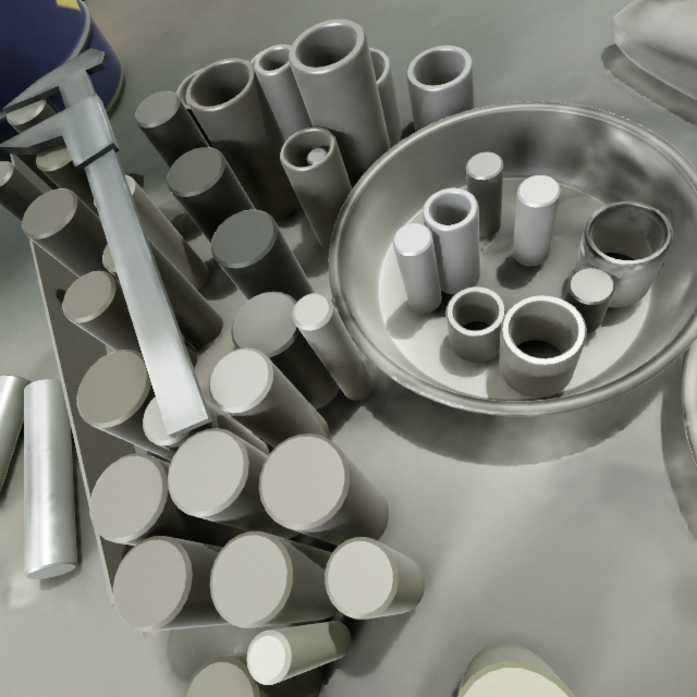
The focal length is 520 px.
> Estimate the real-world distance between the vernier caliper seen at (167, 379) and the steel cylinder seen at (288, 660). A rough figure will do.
0.13 m.
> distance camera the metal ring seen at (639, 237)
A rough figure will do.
0.31 m.
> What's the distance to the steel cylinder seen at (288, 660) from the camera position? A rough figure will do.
0.19 m.
